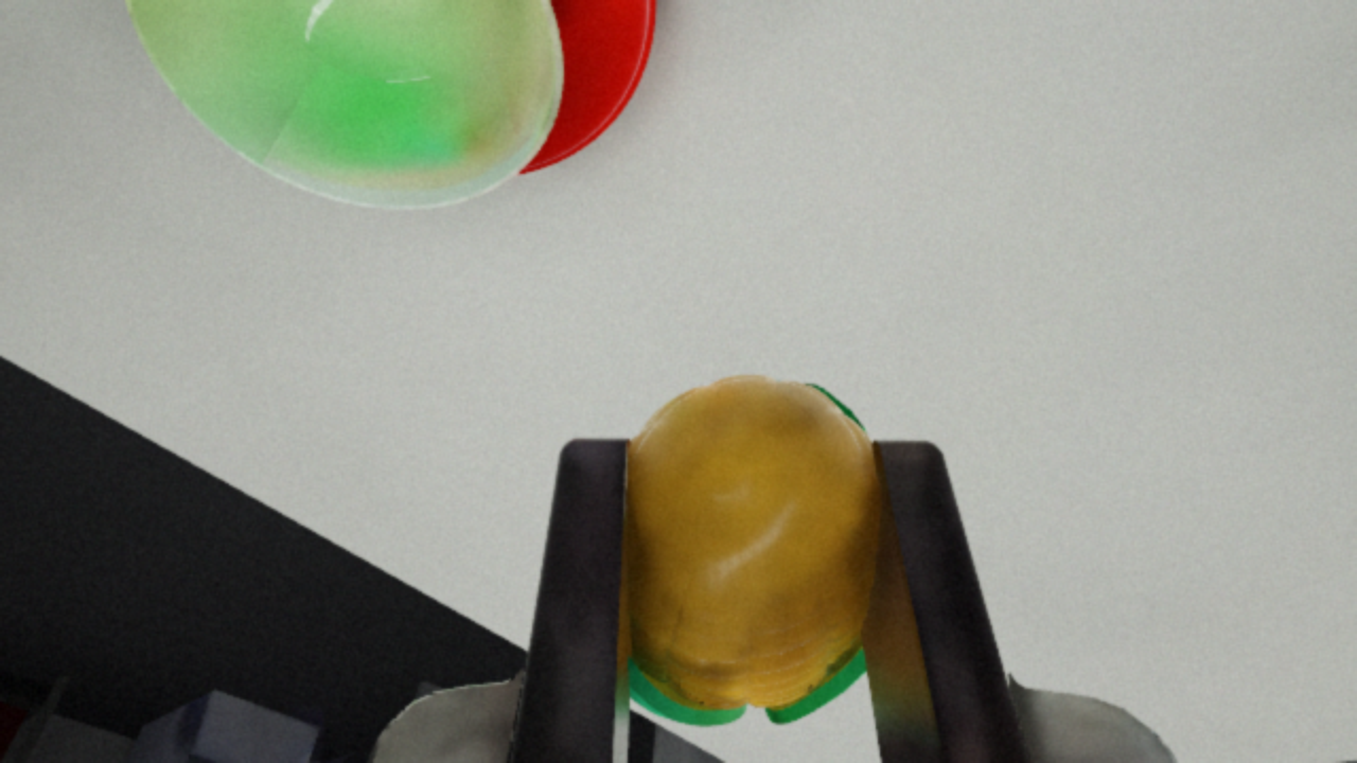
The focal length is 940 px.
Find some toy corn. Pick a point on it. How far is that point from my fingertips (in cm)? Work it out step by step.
Where the fingertips would meet: pixel (745, 492), depth ≈ 10.1 cm
Toy corn: pixel (758, 482), depth ≈ 8.0 cm
Ahead = object depth − fingertip depth = 8.0 − 10.1 = -2.1 cm
Right of the fingertips ≈ -0.1 cm
Down from the fingertips ≈ -0.3 cm
Total distance = √(ahead² + right² + down²) = √((-2.1)² + (-0.1)² + (-0.3)²) = 2.1 cm
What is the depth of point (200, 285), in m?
0.30
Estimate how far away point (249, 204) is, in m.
0.27
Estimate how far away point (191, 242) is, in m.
0.28
